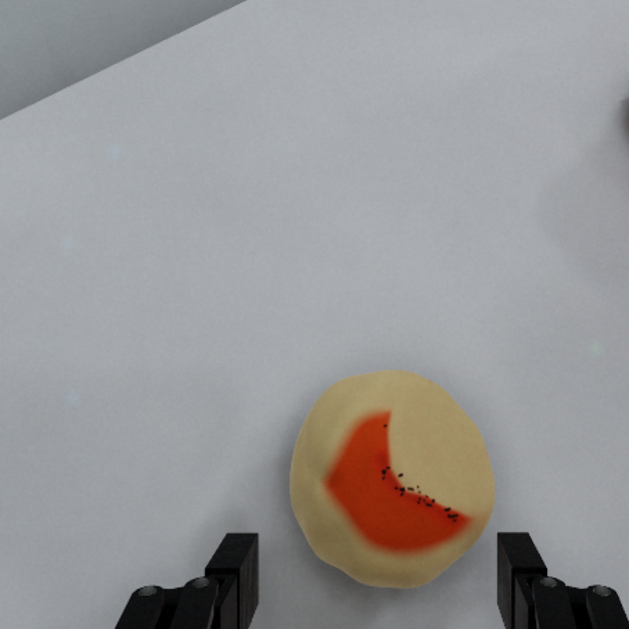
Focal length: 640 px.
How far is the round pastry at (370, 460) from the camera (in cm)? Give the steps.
True span ~ 5.7 cm
Endpoints: (317, 399), (457, 559)
Apparent span = sqrt((457 - 317)**2 + (559 - 399)**2) = 213 px
Distance from the camera = focal length * true span / apparent span = 640 * 5.7 / 213 = 17.1 cm
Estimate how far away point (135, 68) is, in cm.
30.7
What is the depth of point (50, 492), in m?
0.210
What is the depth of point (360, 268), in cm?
25.2
